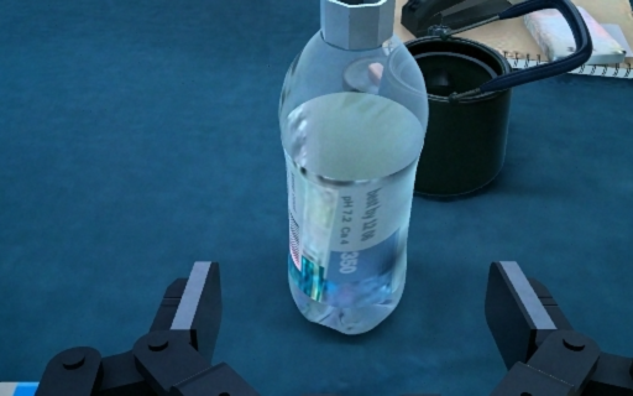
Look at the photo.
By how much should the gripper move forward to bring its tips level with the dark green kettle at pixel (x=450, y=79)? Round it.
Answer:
Approx. 22 centimeters.
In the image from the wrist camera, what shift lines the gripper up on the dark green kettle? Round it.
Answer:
Just 8 centimeters to the right and 1 centimeter up.
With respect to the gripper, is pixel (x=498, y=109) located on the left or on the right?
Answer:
Going by the photo, right.
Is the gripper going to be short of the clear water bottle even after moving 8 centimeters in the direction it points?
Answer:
No.
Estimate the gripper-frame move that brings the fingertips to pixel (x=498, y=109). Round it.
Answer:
Using the gripper's own axes, the move from the fingertips to pixel (x=498, y=109) is 9 centimeters to the right, 1 centimeter up and 16 centimeters forward.
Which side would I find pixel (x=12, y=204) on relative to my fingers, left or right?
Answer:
Left!
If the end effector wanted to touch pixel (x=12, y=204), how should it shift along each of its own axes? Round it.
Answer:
Measured from the fingertips in the gripper frame, pixel (x=12, y=204) lies 20 centimeters to the left, 5 centimeters down and 17 centimeters forward.
